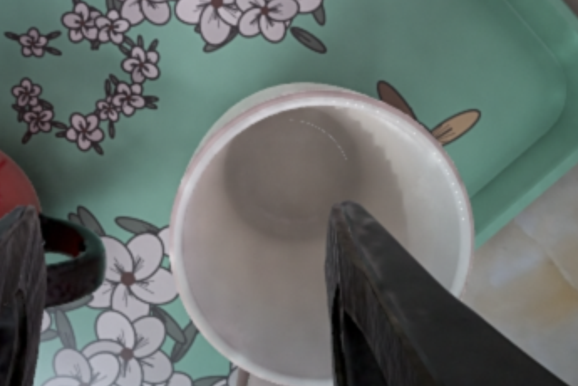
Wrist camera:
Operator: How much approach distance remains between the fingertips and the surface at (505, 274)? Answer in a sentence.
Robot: Only counting the approach direction, the surface at (505, 274) is forward of the fingertip plane by 13.3 cm.
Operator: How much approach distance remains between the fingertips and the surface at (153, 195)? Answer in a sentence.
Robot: Only counting the approach direction, the surface at (153, 195) is forward of the fingertip plane by 14.6 cm.
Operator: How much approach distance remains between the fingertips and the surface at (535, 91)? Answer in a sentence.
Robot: Only counting the approach direction, the surface at (535, 91) is forward of the fingertip plane by 16.3 cm.
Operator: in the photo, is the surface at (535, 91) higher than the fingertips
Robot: Yes.
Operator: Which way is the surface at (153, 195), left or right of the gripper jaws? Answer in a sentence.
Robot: In this image, the surface at (153, 195) sits on the gripper's left.
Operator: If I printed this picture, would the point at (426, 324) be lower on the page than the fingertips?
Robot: Yes.
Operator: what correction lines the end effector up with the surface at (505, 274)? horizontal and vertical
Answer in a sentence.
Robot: For the TCP to aim directly at the surface at (505, 274), the required in-plane correction is 12.5 cm right and 13.7 cm down.
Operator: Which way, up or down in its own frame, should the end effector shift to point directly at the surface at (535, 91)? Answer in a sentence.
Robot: For pointing at the surface at (535, 91), the required vertical shift in the end effector's frame is down.
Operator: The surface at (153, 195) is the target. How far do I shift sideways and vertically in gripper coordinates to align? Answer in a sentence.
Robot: The alignment correction needed for the surface at (153, 195) in gripper coordinates is 2.4 cm left and 10.6 cm down.
